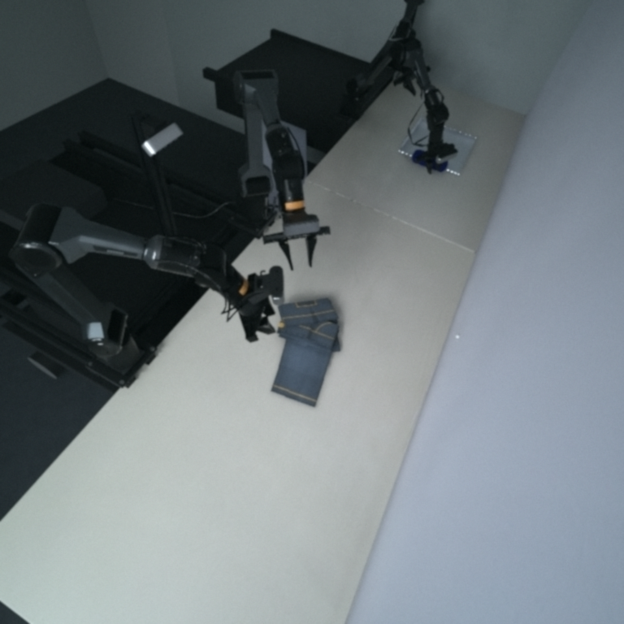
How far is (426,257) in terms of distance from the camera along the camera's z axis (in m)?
1.298

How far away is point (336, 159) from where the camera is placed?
1.554m

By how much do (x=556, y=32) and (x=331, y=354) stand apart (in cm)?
181.7

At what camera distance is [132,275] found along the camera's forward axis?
111.4cm

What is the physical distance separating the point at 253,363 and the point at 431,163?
3.519ft

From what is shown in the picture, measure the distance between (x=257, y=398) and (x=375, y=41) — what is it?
204.1cm

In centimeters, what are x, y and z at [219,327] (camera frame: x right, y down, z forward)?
(-25.3, 4.3, 105.0)

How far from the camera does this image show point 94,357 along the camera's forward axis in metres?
0.925

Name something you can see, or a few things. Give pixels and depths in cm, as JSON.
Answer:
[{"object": "denim trousers", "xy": [308, 373], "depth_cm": 99.8}]

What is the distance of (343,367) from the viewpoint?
1026 millimetres

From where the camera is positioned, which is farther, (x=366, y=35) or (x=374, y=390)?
(x=366, y=35)

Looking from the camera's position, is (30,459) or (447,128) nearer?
(30,459)

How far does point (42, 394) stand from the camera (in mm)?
1626

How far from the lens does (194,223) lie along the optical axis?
1262 millimetres

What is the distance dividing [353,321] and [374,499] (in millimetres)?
471

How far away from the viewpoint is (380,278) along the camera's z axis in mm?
1222

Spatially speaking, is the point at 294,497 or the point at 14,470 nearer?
the point at 294,497

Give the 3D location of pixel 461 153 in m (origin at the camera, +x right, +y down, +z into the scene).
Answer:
(0.653, -0.692, 1.675)
